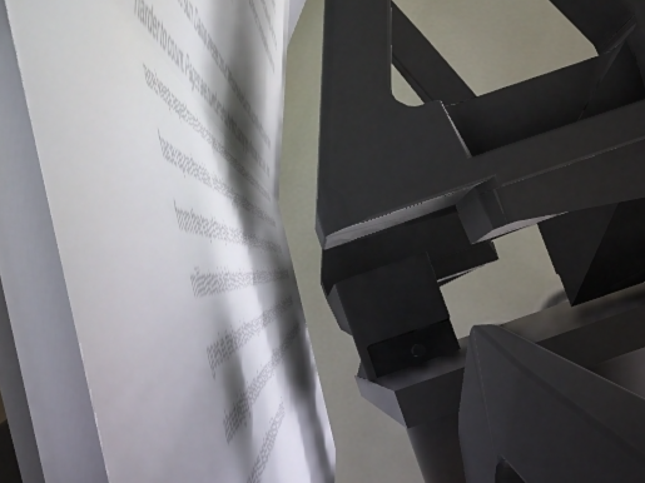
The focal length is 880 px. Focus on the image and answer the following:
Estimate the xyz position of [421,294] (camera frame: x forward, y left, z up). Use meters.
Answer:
(0.180, -0.020, -0.011)

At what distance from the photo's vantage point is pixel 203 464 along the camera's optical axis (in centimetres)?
6.2

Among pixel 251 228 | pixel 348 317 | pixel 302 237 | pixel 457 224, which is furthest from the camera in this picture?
pixel 302 237

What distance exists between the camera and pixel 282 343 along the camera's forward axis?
15.3 cm

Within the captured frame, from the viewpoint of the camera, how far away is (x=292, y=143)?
0.377 m

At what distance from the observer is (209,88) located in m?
0.118

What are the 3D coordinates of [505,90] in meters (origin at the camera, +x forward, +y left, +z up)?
(0.131, -0.027, 0.022)

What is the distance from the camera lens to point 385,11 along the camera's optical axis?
0.132m

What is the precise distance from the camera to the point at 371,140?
12.2 centimetres

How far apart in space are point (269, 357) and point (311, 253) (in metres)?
0.234

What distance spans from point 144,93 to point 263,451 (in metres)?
0.043

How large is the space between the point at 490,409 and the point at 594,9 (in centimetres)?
7.6

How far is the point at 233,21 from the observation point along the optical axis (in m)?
0.138

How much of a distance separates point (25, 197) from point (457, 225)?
0.193m

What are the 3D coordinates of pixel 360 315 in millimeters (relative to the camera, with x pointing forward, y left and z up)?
(180, -8, -15)

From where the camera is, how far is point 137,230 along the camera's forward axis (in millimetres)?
58

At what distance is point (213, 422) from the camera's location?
70 millimetres

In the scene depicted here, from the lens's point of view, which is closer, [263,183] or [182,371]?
[182,371]

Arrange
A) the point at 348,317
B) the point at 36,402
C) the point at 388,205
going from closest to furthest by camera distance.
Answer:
the point at 36,402 → the point at 388,205 → the point at 348,317

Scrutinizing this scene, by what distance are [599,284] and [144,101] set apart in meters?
0.124

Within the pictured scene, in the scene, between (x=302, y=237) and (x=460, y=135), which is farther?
(x=302, y=237)

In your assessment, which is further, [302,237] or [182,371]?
[302,237]
